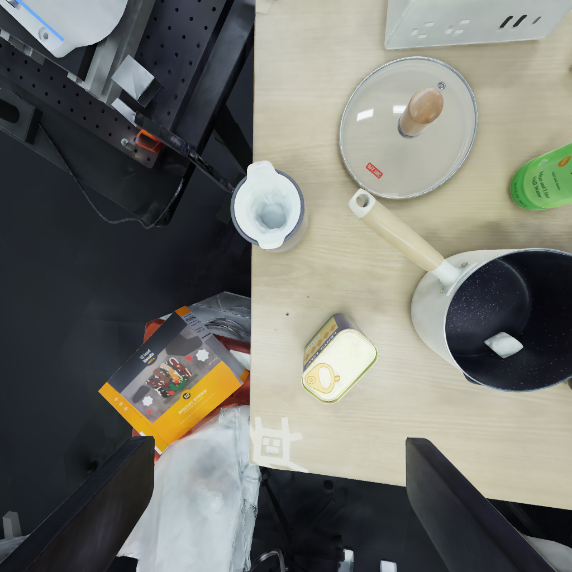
> Checking alignment with the white container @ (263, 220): does the arm go left or right?
(a) right
(b) left
(b)
> In the direction the gripper is pointing, how far off is the white container?
(a) 3.9in
(b) 7.8in
(b)
> How far is the rounded rectangular can from where the fingertips are?
(a) 67.7in
(b) 15.1in
(c) 7.1in
(d) 32.0in
(c)
> Lateral offset, tool tip to the white pot @ (485, 302)?
(a) left by 11.4in
(b) right by 11.4in
(b)
> Operator question: how far should I jog the arm left/right and up/down to center on the glass lid @ (390, 129)?
(a) left by 5.2in, then down by 10.3in
(b) right by 5.2in, then down by 10.3in
(c) left by 5.2in, then up by 10.3in
(d) right by 5.2in, then up by 10.3in
(d)
